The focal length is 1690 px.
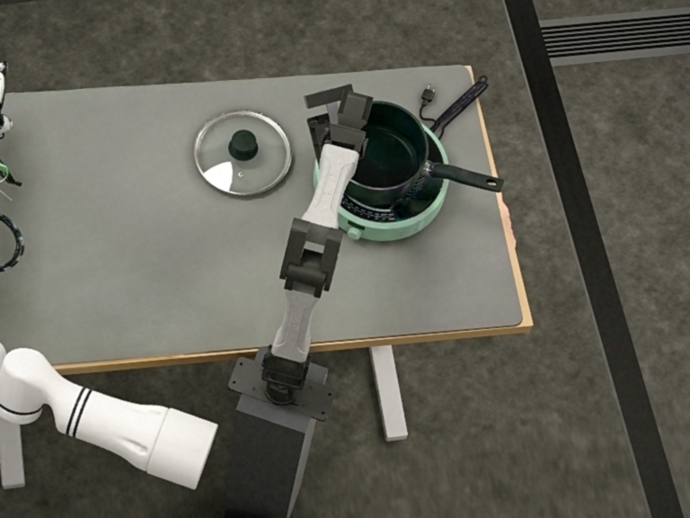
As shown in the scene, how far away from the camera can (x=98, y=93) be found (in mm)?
3467

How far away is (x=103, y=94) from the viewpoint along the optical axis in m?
3.467

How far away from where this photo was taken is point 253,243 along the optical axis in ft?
11.015

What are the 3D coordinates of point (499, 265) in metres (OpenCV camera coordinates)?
(0.311, 0.014, 3.388)

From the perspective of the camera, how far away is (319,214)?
290.9 centimetres

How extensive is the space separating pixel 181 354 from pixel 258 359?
0.149 m

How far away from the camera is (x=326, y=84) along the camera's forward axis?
3.527 meters

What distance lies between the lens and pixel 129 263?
3.314 meters

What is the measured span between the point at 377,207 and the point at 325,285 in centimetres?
44.7

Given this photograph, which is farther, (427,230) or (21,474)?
(21,474)

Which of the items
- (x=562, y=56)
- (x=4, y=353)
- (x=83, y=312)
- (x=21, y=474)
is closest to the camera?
(x=4, y=353)

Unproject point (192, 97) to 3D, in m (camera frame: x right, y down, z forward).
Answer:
(-0.314, -0.333, 3.484)

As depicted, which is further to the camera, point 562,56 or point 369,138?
point 562,56

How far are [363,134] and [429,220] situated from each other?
41.2 centimetres

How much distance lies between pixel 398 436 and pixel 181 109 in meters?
1.014

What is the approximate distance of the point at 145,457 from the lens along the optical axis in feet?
9.027

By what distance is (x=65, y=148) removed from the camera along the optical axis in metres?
3.406
